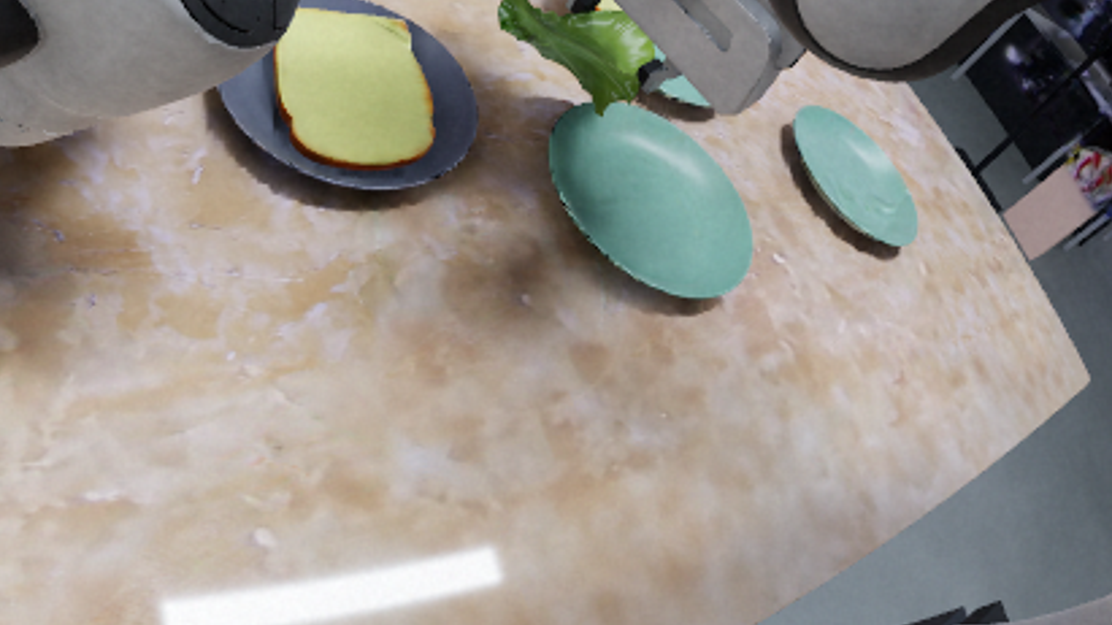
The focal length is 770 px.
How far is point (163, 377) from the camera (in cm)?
34.6
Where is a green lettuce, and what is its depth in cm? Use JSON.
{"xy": [588, 47], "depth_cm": 50.4}
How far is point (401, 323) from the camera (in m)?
0.423
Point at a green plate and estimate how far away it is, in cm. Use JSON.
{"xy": [869, 209], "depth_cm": 72.0}
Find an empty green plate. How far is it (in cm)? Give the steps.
Position in the image: (661, 201)
Endpoints: (565, 113), (738, 286)
Span in the image = sqrt((738 - 565)**2 + (286 - 113)**2) = 245 px
Physical span ~ 17.8 cm
Depth = focal length * physical span / span in the image = 770 * 17.8 / 245 = 55.9 cm
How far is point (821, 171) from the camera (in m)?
0.715
